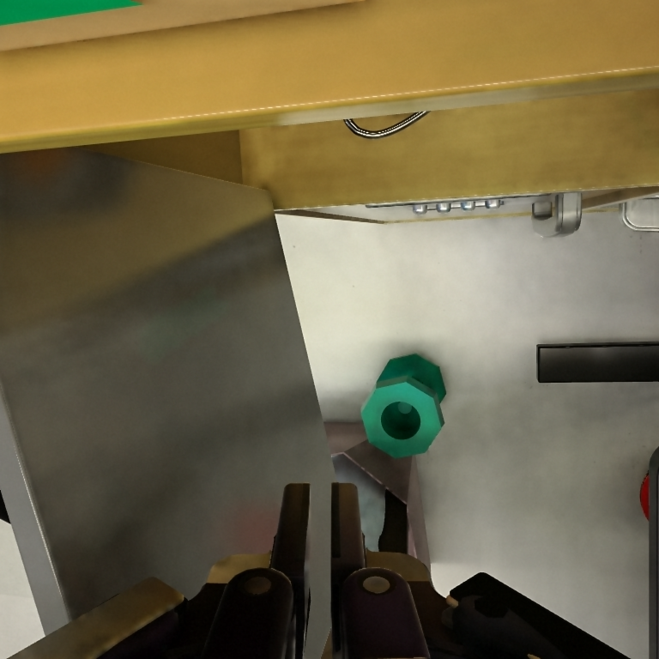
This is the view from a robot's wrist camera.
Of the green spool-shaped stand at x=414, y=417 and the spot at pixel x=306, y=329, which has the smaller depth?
The green spool-shaped stand at x=414, y=417 sits closer.
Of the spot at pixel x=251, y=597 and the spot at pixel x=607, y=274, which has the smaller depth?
The spot at pixel x=251, y=597 sits closer.
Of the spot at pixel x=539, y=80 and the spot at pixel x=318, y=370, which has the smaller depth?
The spot at pixel x=539, y=80 sits closer.
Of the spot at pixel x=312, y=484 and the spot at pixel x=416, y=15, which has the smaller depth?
The spot at pixel x=416, y=15 sits closer.
